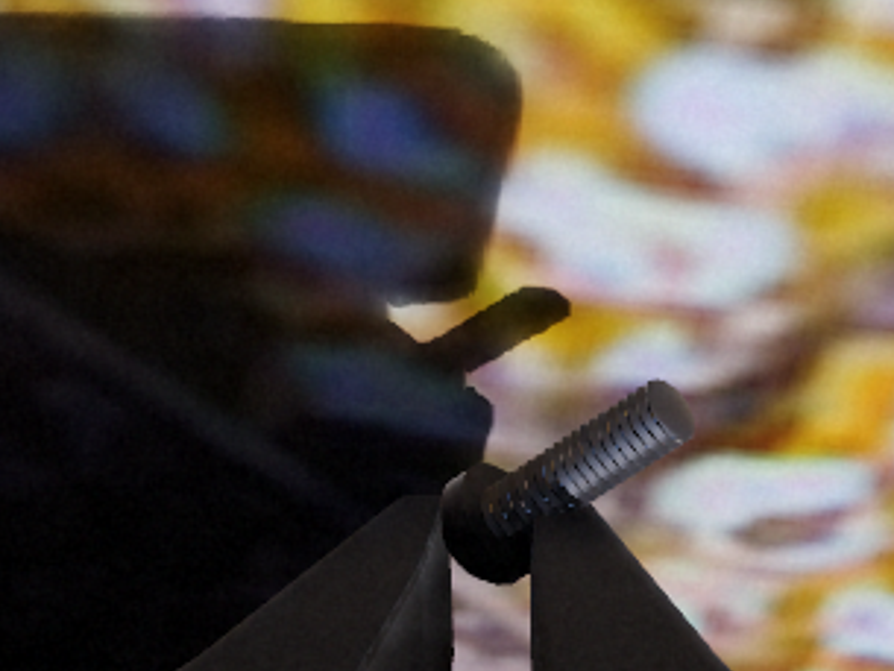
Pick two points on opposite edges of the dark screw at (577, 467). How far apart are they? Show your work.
True size ~ 1.6 cm
Endpoints: (449, 553), (682, 398)
Size in pixels = sqrt((682 - 449)**2 + (553 - 398)**2) = 280 px
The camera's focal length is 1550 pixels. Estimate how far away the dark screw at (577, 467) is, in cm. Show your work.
Distance from the camera = focal length * true size / size in pixels = 1550 * 1.6 / 280 = 8.9 cm
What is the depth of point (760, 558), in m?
0.114
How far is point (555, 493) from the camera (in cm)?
8.6
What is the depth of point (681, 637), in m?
0.064
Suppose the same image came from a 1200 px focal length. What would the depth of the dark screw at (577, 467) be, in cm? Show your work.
Distance from the camera = focal length * true size / size in pixels = 1200 * 1.6 / 280 = 6.9 cm
